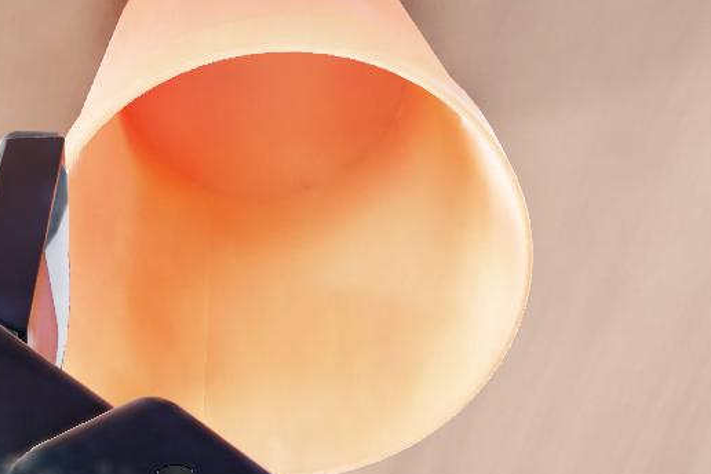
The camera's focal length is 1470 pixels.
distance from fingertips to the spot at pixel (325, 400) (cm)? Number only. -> 9.3
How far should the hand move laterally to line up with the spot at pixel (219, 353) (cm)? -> left: 2.6
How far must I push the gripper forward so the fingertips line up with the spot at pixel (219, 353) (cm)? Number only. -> 6.9
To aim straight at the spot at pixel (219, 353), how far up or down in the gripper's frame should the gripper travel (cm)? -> down: 7.2
